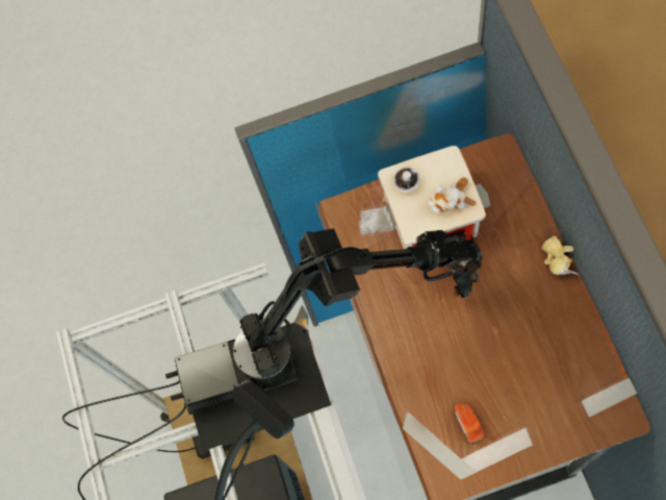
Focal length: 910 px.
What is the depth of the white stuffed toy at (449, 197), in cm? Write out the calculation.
Actual span ~ 6.5 cm
Edges: (428, 204), (463, 193)
Span in pixels = sqrt((463 - 428)**2 + (204 - 193)**2) = 37 px
Depth = focal length * actual span / span in pixels = 910 * 6.5 / 37 = 159.9 cm
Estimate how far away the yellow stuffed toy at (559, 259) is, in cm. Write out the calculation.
Actual span ~ 7.1 cm
Edges: (553, 236), (563, 274)
Span in pixels = sqrt((563 - 553)**2 + (274 - 236)**2) = 39 px
Depth = focal length * actual span / span in pixels = 910 * 7.1 / 39 = 165.7 cm
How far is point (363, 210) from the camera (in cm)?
170.9
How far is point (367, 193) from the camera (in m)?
1.722
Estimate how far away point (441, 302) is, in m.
1.633
